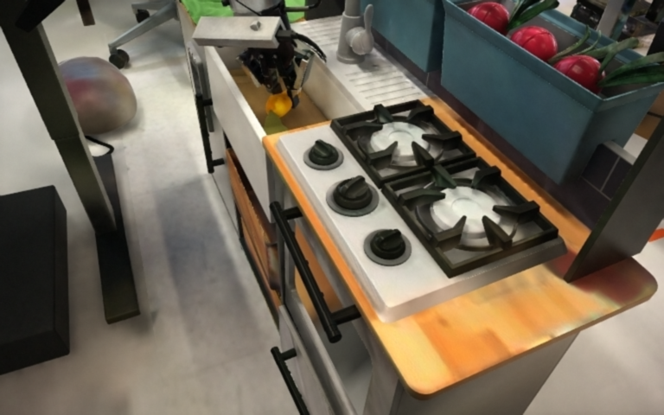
Distance of the stove knob at (x=347, y=198) from the lens? Answer in a sentence.
=> In this image, the depth of the stove knob at (x=347, y=198) is roughly 53.1 cm.
What is the distance between the spot at (x=38, y=339) and the spot at (x=174, y=347), measured point to point? Answer in a sentence.
=> The distance of the spot at (x=38, y=339) from the spot at (x=174, y=347) is about 26.1 cm.
How much is the distance from the toy radish at (x=581, y=71) to the office chair at (x=170, y=9)? Reply in plain English.
=> Straight-line distance, the toy radish at (x=581, y=71) to the office chair at (x=170, y=9): 178.8 cm.
Depth estimate for the office chair at (x=170, y=9), please. Answer in a sentence.
=> The picture puts the office chair at (x=170, y=9) at a depth of 190.2 cm.
Which of the toy radish at (x=581, y=71) and the drawer at (x=298, y=361) is at the greater distance from the camera? Answer in a sentence.
=> As for the toy radish at (x=581, y=71) and the drawer at (x=298, y=361), the farther away is the drawer.
